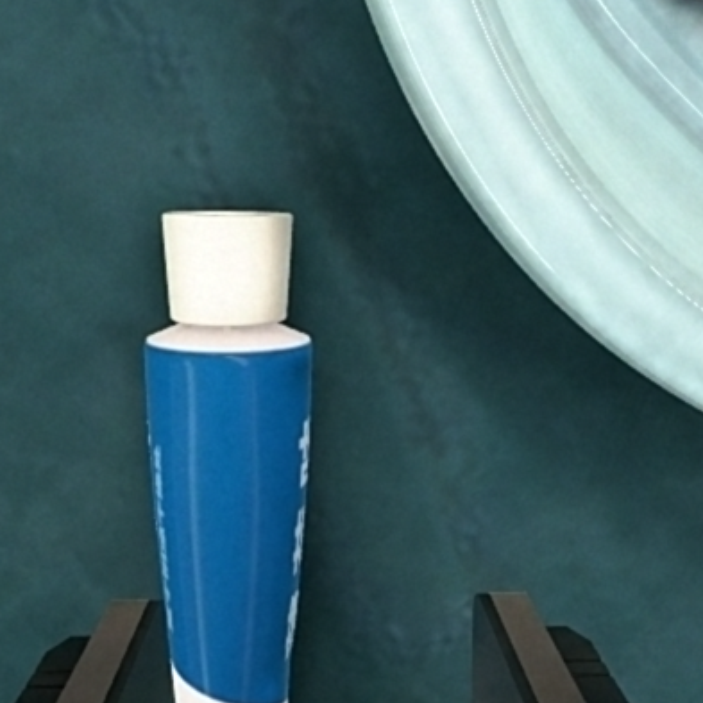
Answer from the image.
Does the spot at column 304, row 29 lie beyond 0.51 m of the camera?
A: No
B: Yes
A
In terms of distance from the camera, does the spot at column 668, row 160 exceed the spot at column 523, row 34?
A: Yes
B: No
A
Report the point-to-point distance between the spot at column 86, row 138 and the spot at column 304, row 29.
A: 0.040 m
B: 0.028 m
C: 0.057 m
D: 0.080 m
C
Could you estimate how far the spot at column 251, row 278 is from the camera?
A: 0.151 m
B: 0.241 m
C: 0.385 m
B
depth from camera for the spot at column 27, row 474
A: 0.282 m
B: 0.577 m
A
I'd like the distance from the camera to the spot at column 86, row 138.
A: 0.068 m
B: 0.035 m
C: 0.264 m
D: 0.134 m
C
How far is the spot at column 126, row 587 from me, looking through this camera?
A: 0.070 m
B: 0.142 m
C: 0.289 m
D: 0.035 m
C
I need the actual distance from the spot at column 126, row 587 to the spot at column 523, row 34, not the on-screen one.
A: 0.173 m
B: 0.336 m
A
